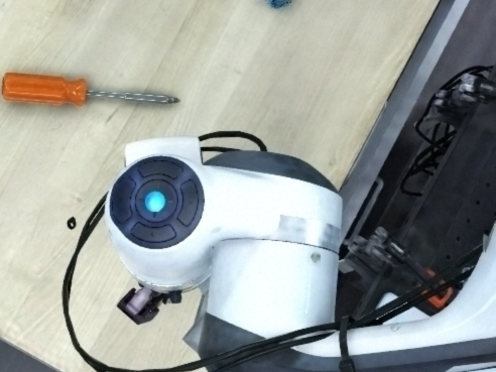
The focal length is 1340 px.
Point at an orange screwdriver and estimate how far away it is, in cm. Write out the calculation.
Position in the image: (33, 89)
Endpoints: (2, 85), (180, 100)
Span in the image = √((180 - 2)² + (100 - 85)²) = 179 px
Actual span ≈ 19.2 cm
Depth = focal length × actual span / span in the image = 1340 × 19.2 / 179 = 143.7 cm
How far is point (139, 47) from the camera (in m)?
1.45
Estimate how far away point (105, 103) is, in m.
1.43
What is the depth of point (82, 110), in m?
1.43
